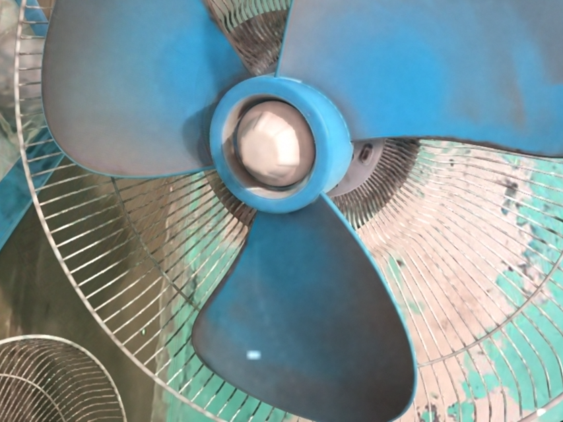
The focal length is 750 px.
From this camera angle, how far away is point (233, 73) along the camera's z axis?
0.445m

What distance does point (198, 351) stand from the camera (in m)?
0.516

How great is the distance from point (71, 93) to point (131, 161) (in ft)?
0.212

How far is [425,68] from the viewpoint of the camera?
15.32 inches

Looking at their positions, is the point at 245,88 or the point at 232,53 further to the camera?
the point at 232,53

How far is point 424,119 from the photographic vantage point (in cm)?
40.1

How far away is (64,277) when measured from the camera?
0.789 metres

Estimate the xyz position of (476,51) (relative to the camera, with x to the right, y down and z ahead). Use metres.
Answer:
(0.097, -0.079, 0.375)

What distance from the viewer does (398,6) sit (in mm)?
380

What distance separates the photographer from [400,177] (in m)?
0.451

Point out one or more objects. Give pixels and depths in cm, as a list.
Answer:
- fan blade cap nut (281, 162): 40.9 cm
- white back wire guard (355, 172): 46.7 cm

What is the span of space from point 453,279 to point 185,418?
404mm

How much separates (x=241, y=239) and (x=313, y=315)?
1.796ft

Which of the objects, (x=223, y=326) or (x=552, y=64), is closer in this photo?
(x=552, y=64)

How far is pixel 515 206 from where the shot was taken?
2.875 ft

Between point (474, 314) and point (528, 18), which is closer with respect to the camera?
point (528, 18)

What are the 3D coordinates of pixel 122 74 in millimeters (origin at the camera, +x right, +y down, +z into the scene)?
(-100, -86, 473)

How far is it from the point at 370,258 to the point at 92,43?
0.741 feet
